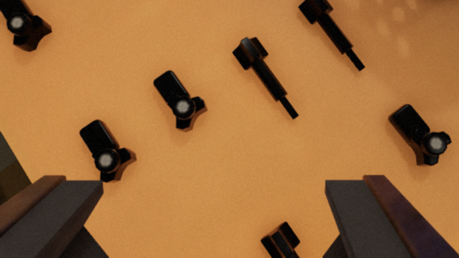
The small black screw @ (x=244, y=55) vs the point at (x=29, y=35), closer to tool tip?
Answer:
small black screw @ (x=244, y=55)
How far must you still advance to be level with the black knobbed fitting @ (x=423, y=152)? Answer in metres. Number only.
Answer:
0.108
Does reaching the black knobbed fitting @ (x=423, y=152) mean moving the hand left or right?
Answer:
right
